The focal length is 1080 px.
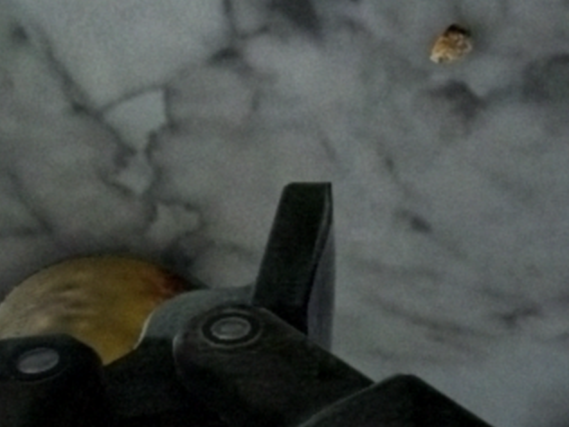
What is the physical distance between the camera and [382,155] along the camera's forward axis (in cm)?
30.0

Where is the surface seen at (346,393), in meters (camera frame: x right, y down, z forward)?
(0.006, 0.017, 0.100)

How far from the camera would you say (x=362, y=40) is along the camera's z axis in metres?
0.285

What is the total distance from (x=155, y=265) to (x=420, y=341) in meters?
0.082

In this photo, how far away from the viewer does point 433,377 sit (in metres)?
0.331

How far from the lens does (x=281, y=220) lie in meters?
0.139

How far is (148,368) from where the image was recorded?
0.382 ft

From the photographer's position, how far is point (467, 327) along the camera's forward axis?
321 millimetres

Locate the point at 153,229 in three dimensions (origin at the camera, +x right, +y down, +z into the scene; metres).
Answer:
(-0.038, 0.005, 0.318)

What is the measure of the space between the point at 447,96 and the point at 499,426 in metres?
0.112

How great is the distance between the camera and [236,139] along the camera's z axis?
30.3cm

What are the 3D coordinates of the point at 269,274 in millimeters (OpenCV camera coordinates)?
(-2, 7, 127)

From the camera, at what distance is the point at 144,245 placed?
321 millimetres

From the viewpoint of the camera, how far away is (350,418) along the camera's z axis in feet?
0.297
